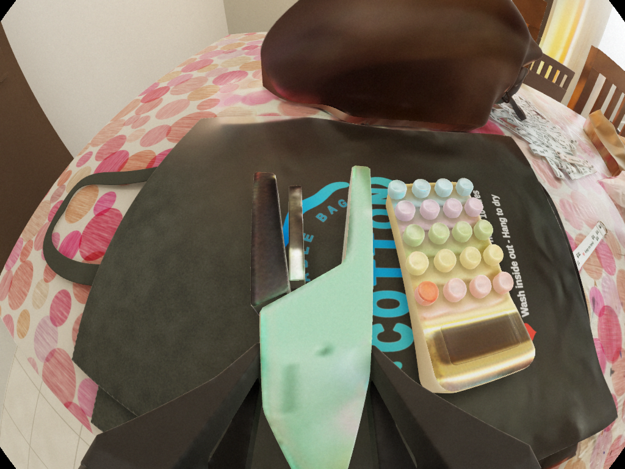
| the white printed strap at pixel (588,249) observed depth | 186 mm. |
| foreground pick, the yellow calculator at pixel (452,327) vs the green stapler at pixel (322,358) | The green stapler. |
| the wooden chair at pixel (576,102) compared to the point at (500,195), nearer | The point at (500,195). |
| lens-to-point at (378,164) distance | 216 mm. |
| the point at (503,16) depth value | 142 mm. |
